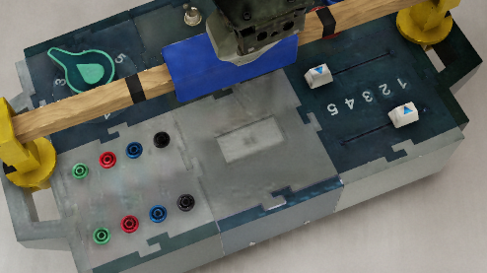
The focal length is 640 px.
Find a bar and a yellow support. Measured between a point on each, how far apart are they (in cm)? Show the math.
Bar: pixel (146, 80), depth: about 46.9 cm
Yellow support: pixel (427, 22), depth: about 51.6 cm
Difference across the image: about 22.8 cm
Depth difference = 51.6 - 46.9 = 4.7 cm
Straight-line distance = sqrt(difference across the image^2 + depth difference^2) = sqrt(22.8^2 + 4.7^2) = 23.3 cm
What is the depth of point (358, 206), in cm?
56.8
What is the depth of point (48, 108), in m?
0.468
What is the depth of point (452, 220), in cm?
55.4
